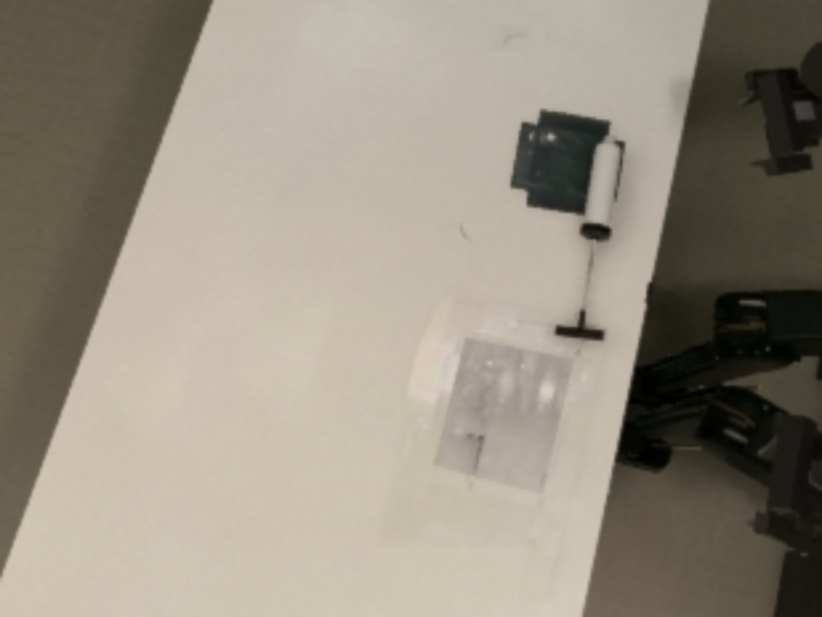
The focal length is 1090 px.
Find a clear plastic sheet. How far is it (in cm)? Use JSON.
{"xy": [466, 456], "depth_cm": 140.1}
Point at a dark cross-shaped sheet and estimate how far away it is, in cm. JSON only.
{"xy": [546, 171], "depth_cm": 152.5}
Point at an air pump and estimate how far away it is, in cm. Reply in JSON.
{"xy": [599, 195], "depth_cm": 147.5}
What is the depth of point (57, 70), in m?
2.336
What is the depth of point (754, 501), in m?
2.158
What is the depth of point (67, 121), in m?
2.303
